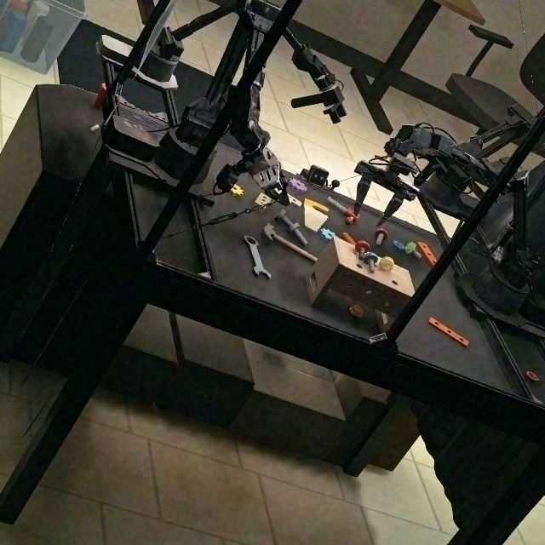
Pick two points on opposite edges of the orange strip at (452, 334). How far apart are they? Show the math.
Physical size ≈ 11.0 cm
Edges: (429, 319), (467, 344)
Apparent size = sqrt((467 - 429)^2 + (344 - 319)^2) = 45 px
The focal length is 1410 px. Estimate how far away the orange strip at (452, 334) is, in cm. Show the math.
Distance from the camera = focal length * physical size / apparent size = 1410 * 11.0 / 45 = 344.7 cm
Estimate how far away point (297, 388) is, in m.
4.087
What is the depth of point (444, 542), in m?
4.150
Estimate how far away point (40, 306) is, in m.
3.672
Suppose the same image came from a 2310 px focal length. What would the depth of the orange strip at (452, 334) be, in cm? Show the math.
Distance from the camera = focal length * physical size / apparent size = 2310 * 11.0 / 45 = 564.7 cm
